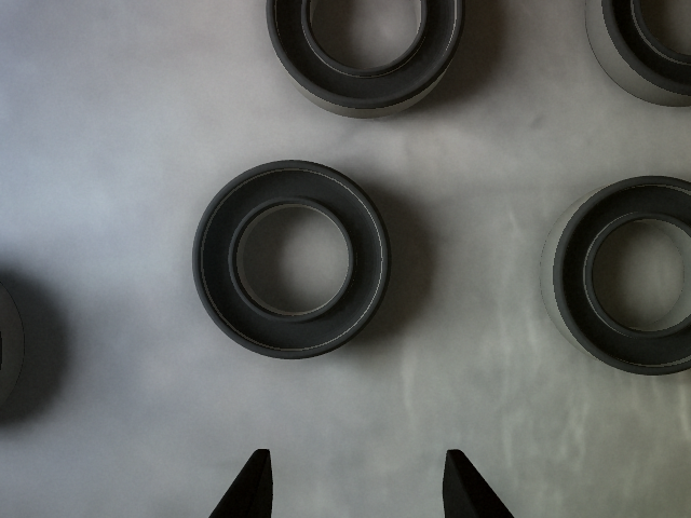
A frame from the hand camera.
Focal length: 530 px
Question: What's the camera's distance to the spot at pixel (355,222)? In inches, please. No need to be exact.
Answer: 8

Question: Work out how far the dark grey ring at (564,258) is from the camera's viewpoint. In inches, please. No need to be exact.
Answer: 8

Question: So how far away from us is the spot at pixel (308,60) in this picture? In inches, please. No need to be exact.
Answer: 8

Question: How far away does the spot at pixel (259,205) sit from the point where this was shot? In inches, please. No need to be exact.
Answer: 8

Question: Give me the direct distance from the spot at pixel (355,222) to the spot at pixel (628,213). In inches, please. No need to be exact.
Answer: 4

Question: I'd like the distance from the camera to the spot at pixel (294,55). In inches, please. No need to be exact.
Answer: 8

